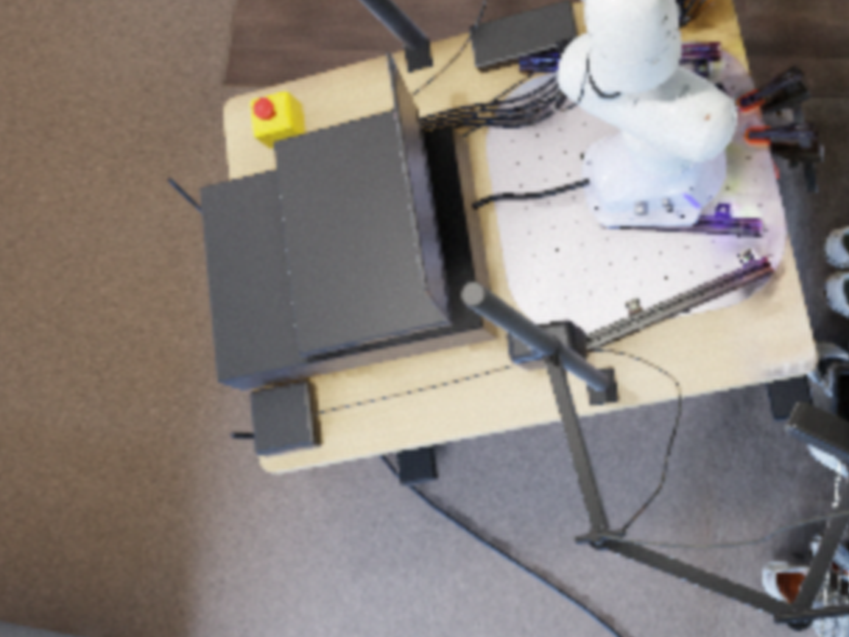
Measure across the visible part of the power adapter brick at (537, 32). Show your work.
Physical span ≈ 18.4 cm
Edges: (472, 51), (577, 22)
Span in pixels = √((577 - 472)² + (51 - 22)²) = 109 px
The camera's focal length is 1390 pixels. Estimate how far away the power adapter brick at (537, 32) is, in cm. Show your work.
Distance from the camera = focal length · physical span / span in pixels = 1390 · 18.4 / 109 = 234.6 cm
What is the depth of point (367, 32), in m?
3.398
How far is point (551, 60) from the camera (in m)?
2.280
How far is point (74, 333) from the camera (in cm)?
346.6
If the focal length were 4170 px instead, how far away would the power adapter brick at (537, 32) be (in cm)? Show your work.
Distance from the camera = focal length · physical span / span in pixels = 4170 · 18.4 / 109 = 703.9 cm
